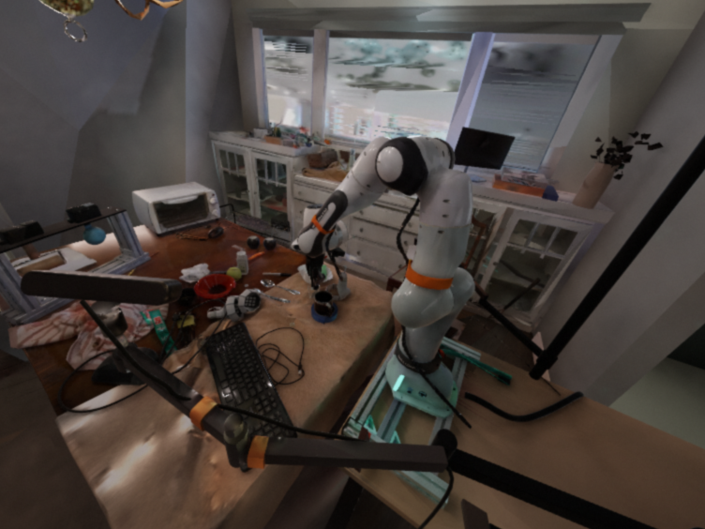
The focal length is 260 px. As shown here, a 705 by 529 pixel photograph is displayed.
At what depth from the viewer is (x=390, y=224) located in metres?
2.261

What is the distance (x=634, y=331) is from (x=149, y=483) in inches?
71.51

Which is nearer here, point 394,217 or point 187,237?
point 187,237

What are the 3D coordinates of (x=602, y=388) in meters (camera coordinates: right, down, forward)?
(1.250, 0.619, 1.309)

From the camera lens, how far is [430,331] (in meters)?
0.687

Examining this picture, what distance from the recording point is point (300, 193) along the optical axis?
2541 mm

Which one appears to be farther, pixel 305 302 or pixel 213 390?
pixel 305 302

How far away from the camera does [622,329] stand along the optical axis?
124.3 centimetres

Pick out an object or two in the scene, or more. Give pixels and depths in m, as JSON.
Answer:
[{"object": "white toaster oven", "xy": [166, 213], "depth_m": 1.404}, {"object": "red bowl", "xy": [226, 283], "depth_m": 1.121}]

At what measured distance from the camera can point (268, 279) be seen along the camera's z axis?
1190 mm

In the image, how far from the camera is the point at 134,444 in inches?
24.34

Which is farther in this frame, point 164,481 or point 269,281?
point 269,281

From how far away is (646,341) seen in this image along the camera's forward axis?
1133 mm

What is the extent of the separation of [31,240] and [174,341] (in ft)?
1.857

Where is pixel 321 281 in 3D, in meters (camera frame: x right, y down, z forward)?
(-0.124, 0.067, 1.026)

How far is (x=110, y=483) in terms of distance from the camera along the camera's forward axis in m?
0.559

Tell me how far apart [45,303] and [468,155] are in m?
2.368

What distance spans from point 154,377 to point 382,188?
1.926 feet
